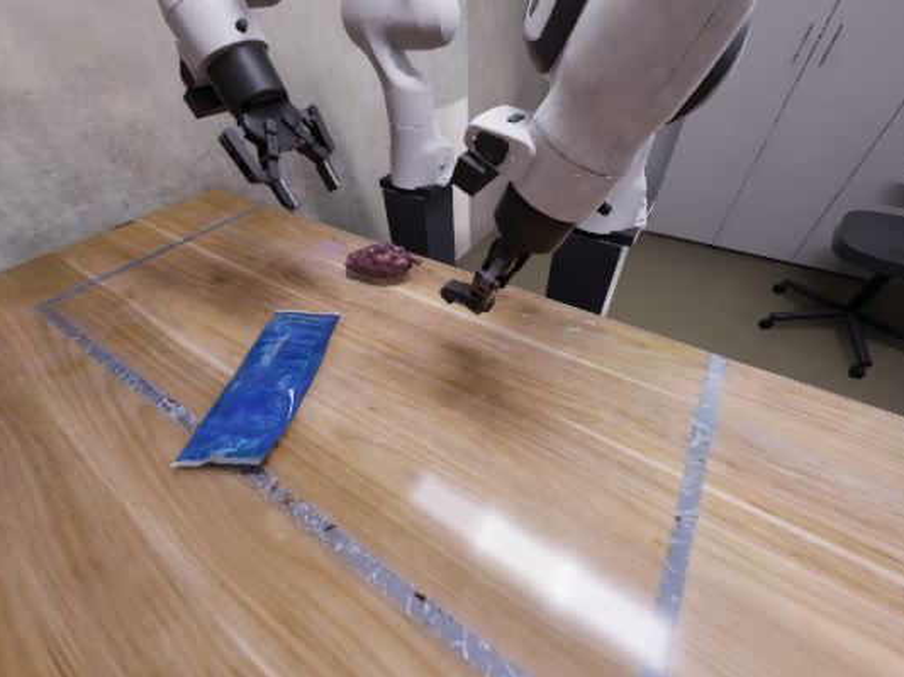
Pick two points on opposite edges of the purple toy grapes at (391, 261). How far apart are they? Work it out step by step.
Real size ~ 14.7 cm
Opposite edges: (345, 261), (422, 261)
Apparent size = 422 - 345 = 77 px
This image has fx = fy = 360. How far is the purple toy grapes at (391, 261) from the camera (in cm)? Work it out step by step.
Distance = focal length * real size / apparent size = 360 * 14.7 / 77 = 68.7 cm
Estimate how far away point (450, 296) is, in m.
0.47
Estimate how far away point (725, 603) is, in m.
0.31
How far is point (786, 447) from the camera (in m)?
0.41
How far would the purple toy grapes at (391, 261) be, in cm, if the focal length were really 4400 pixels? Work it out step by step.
Distance = focal length * real size / apparent size = 4400 * 14.7 / 77 = 840.0 cm
